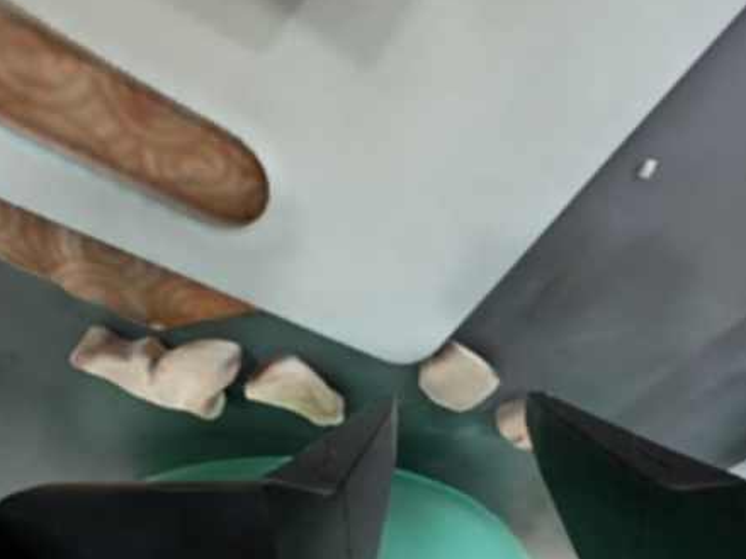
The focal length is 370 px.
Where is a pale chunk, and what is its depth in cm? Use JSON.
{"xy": [471, 376], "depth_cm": 12.4}
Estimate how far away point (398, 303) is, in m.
0.109
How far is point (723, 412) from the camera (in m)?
0.156
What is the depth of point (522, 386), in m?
0.145
